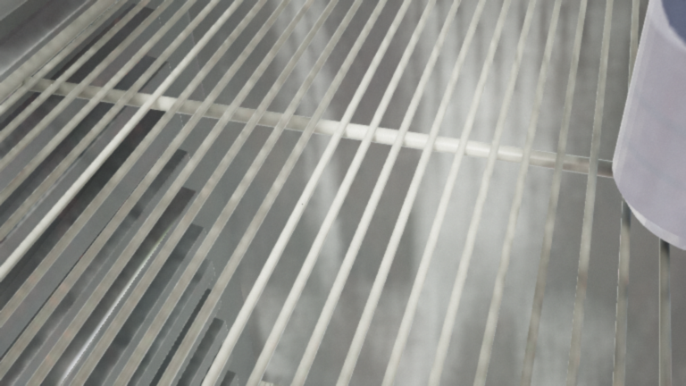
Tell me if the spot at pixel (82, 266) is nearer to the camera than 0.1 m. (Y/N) N.
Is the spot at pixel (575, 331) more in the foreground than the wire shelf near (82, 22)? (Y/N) Y.
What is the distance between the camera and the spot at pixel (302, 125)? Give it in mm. 261
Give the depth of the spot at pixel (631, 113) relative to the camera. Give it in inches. 7.8
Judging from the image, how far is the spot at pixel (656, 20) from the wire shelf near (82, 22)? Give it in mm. 230
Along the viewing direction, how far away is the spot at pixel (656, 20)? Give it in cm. 17.8
